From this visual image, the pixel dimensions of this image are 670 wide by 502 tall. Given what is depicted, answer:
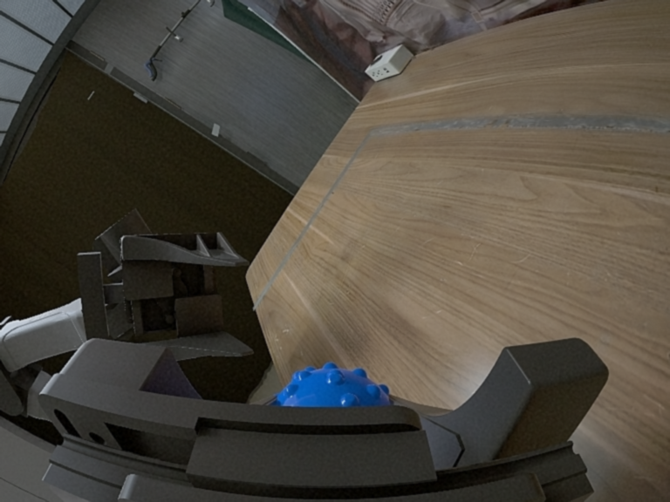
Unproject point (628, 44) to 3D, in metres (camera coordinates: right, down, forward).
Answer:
(0.339, -0.239, 0.229)

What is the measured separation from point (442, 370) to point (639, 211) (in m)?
0.215

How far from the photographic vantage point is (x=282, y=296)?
24.85 inches

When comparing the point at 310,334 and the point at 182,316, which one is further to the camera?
the point at 310,334

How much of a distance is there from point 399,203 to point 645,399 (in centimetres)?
38.9

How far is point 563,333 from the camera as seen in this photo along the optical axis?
20.1 cm

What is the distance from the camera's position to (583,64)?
28.3cm

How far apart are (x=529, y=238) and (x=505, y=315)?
2.92 inches

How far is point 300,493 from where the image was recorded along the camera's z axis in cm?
3.1

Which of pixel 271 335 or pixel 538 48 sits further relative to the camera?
pixel 271 335

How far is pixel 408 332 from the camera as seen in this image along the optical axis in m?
0.332

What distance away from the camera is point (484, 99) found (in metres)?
0.419

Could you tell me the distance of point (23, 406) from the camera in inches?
11.92

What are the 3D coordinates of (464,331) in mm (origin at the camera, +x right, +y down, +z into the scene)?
(114, 71, 277)

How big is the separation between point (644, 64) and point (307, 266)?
0.594m

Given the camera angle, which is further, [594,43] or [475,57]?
[475,57]

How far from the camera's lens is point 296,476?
0.104ft
